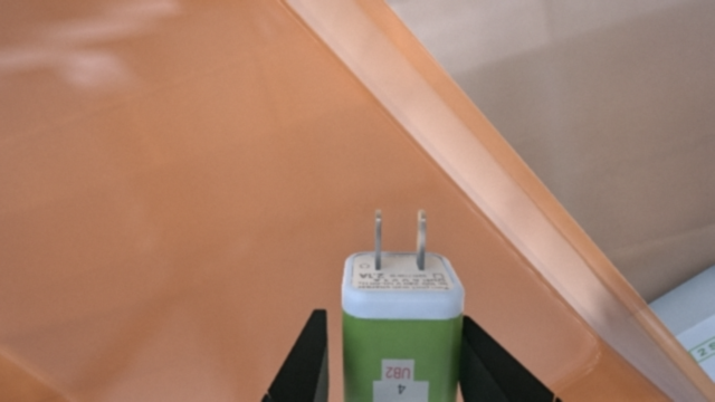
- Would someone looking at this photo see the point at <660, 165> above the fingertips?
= Yes
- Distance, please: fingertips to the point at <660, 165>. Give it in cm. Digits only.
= 9.5
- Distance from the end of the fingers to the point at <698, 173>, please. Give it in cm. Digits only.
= 10.4
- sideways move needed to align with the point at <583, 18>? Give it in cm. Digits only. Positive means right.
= 5.0
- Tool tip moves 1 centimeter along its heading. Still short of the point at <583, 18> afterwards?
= Yes
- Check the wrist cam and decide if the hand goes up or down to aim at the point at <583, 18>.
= up
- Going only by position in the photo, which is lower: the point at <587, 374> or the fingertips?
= The point at <587, 374>
